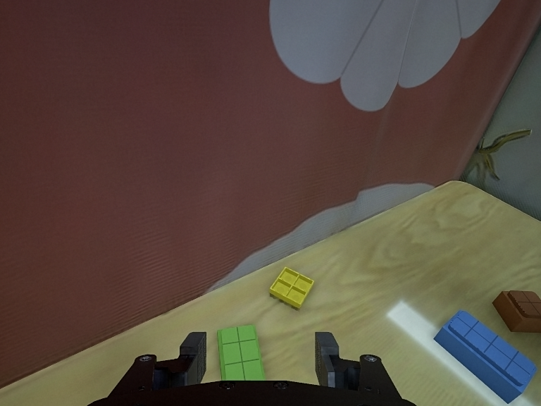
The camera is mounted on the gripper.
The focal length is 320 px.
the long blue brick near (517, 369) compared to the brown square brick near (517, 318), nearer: the long blue brick
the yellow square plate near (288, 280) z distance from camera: 31.3 cm
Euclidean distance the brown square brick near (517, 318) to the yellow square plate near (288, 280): 20.8 cm
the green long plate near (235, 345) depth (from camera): 25.1 cm
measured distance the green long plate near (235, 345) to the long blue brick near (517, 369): 21.4 cm
